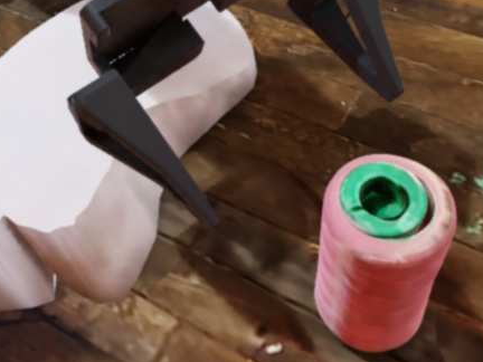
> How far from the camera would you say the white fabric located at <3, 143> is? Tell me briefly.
Estimated at 36.4 cm.
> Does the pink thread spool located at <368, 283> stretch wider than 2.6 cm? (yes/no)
Yes
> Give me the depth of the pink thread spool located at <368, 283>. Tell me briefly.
Around 23.5 cm.
